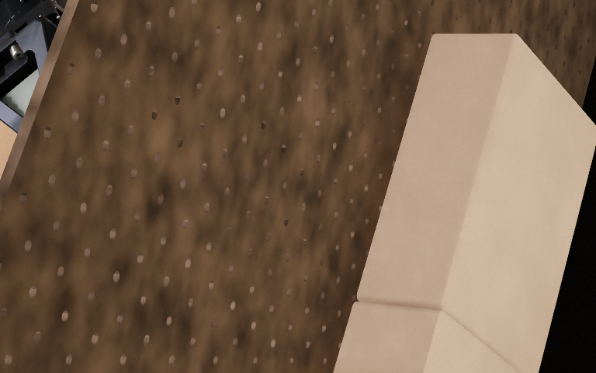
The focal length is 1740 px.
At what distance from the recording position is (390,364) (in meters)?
0.829

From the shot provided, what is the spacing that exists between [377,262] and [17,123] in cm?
26.4

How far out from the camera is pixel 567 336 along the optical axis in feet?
3.752

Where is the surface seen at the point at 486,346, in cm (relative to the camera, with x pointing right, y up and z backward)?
(9.4, -8.0, -86.7)

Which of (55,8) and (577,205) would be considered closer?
(577,205)

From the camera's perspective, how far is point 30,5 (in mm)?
1090

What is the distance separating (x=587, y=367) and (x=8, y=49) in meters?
0.422

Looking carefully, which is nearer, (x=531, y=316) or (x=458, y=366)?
(x=458, y=366)

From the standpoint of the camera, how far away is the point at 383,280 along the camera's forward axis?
85.2cm

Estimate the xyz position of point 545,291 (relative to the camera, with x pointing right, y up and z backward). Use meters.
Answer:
(0.130, -0.055, -0.914)

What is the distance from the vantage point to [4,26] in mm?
1098

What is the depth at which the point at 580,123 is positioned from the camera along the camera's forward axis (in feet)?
3.074

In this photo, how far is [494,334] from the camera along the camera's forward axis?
871 millimetres

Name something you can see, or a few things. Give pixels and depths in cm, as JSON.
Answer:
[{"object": "long tan block", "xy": [492, 183], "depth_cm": 86.2}]

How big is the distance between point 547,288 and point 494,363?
0.210ft

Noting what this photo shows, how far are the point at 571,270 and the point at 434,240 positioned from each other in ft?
1.113

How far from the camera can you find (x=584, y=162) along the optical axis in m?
0.943
